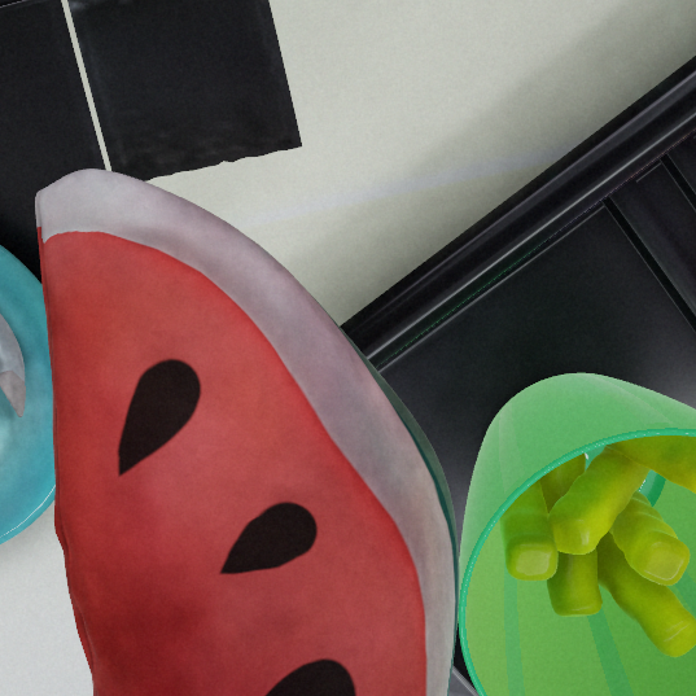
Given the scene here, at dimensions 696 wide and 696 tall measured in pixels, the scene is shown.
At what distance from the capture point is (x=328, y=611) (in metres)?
0.128

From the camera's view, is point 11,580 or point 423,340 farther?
point 11,580

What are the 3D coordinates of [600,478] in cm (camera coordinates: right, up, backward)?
(6.0, -3.1, -24.3)

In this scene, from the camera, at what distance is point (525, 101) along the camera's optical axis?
0.254m

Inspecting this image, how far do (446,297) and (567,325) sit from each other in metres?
0.047

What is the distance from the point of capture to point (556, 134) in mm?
256

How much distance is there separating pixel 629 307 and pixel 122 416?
6.93 inches

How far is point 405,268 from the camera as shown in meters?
0.266

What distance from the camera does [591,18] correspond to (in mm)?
248

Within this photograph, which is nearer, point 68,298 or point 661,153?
point 68,298

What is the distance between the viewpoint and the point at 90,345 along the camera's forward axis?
0.123 meters

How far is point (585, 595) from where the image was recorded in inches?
9.68

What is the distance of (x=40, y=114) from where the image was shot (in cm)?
25.5

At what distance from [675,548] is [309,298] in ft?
0.435

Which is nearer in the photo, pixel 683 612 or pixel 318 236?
pixel 683 612

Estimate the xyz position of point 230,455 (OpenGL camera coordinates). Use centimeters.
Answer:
(-1.4, -1.3, -12.5)

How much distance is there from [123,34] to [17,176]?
46 mm
